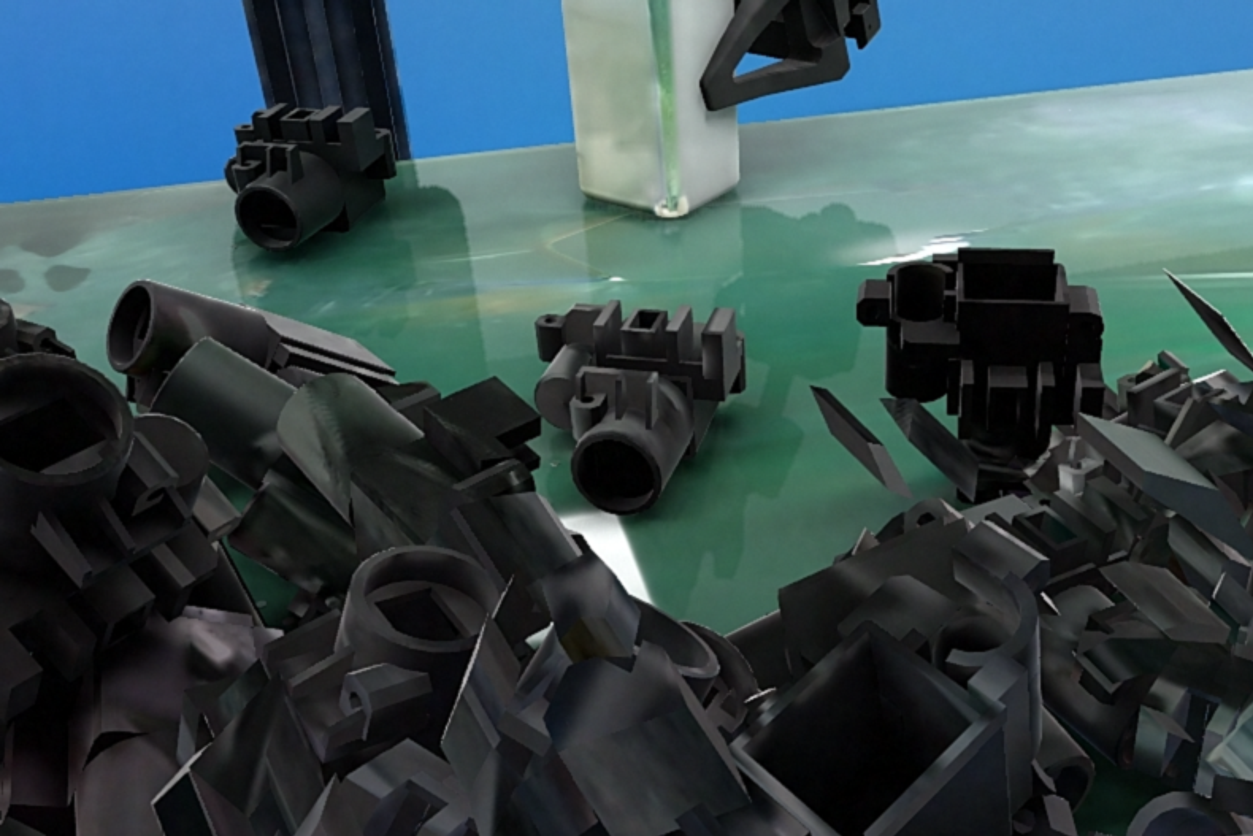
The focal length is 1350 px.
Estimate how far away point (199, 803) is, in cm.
21.8
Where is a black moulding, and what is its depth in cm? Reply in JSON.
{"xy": [651, 376], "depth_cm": 37.3}
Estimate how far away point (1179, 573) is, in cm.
29.9
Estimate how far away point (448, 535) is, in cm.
23.6
